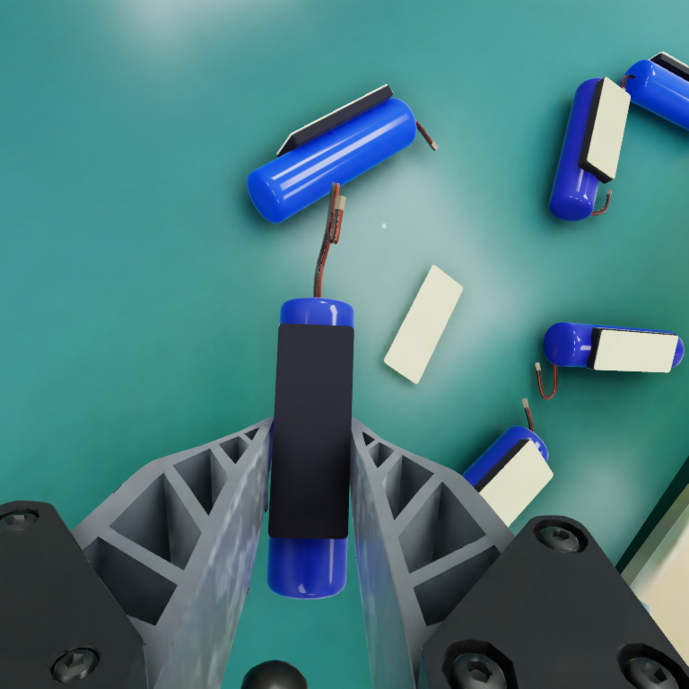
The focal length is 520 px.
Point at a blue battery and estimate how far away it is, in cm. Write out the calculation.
Position in the image: (327, 157)
Edges: (320, 121), (348, 182)
Size in pixels = sqrt((348 - 320)**2 + (182 - 121)**2) = 67 px
Real size ~ 2.1 cm
Depth = focal length * real size / size in pixels = 520 * 2.1 / 67 = 16.3 cm
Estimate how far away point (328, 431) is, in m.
0.108
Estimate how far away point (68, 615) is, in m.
0.046
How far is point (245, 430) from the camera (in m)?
0.108
